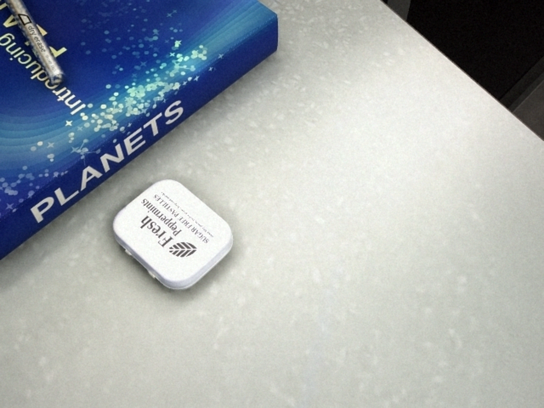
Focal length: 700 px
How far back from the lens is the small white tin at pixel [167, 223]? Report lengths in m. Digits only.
0.389
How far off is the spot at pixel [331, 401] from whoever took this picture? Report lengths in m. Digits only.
0.352
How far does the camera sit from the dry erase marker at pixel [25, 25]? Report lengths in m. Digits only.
0.427
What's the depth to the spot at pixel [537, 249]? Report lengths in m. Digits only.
0.398
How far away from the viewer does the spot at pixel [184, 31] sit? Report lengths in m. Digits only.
0.437
